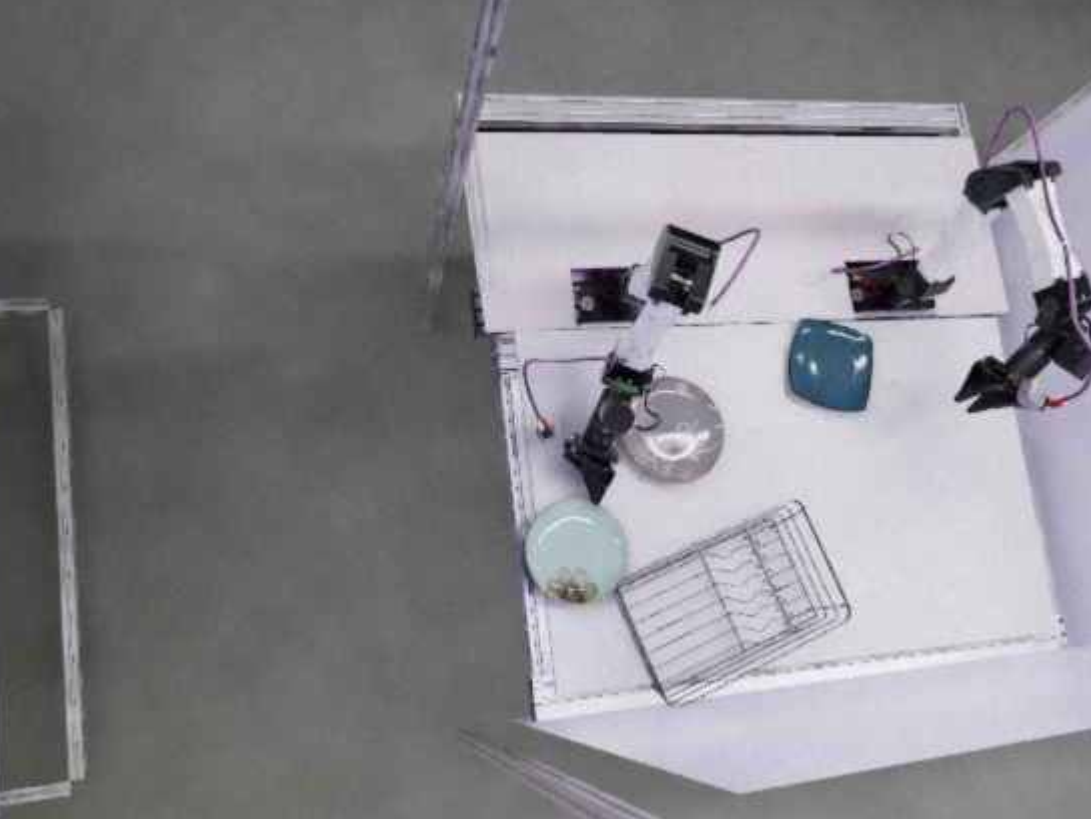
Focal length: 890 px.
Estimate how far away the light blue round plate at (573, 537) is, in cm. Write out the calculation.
Real size ≈ 19.9 cm
Opposite edges: (576, 498), (576, 604)
Size in the image = 604 - 498 = 106 px
Depth = focal length × real size / size in the image = 890 × 19.9 / 106 = 167.1 cm
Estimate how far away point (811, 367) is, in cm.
186.4
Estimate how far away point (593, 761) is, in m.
2.38
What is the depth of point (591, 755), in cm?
238.4
